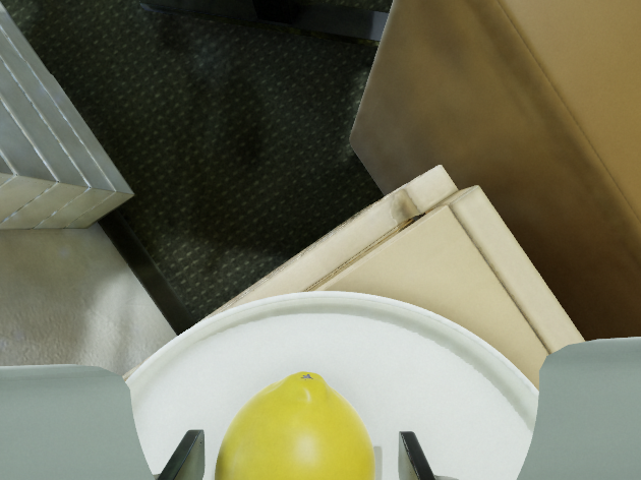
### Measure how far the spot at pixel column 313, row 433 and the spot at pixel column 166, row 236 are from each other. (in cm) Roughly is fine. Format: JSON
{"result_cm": 87}

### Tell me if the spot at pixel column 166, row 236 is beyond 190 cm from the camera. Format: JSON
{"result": false}

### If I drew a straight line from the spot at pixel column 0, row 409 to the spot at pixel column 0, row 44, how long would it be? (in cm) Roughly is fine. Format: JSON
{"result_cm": 90}

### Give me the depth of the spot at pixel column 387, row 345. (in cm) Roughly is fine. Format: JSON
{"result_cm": 19}

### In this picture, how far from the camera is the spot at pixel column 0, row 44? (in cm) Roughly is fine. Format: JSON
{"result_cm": 64}

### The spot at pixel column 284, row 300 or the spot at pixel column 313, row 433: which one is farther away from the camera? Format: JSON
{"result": "spot at pixel column 284, row 300"}

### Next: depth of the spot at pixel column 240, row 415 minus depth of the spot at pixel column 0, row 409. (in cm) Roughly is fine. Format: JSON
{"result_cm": 14}

